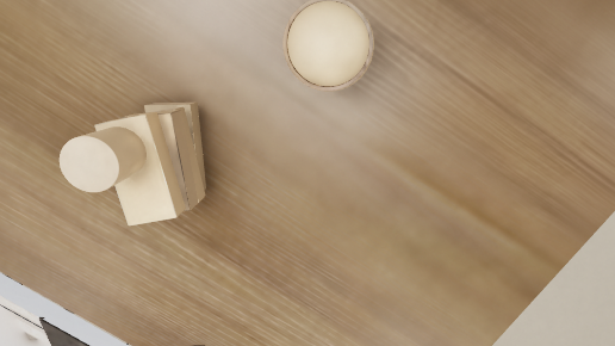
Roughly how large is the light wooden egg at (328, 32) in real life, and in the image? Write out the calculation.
Real size ≈ 4.0 cm
Endpoints: (328, 1), (328, 85)
Size in the image = 85 - 1 = 84 px
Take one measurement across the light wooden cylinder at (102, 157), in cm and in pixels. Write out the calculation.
Real size ≈ 2.7 cm
Endpoints: (94, 132), (112, 185)
Size in the image = √((112 - 94)² + (185 - 132)²) = 56 px
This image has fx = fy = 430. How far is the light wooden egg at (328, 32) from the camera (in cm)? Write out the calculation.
Distance = focal length × real size / size in the image = 430 × 4.0 / 84 = 20.5 cm
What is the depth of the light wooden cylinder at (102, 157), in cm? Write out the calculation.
Distance = focal length × real size / size in the image = 430 × 2.7 / 56 = 20.7 cm
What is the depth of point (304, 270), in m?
0.319
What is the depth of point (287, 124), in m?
0.291
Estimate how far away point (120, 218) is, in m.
0.312
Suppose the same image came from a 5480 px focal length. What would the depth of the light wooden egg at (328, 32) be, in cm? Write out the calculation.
Distance = focal length × real size / size in the image = 5480 × 4.0 / 84 = 261.0 cm
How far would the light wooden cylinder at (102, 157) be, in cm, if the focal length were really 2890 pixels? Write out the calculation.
Distance = focal length × real size / size in the image = 2890 × 2.7 / 56 = 139.3 cm
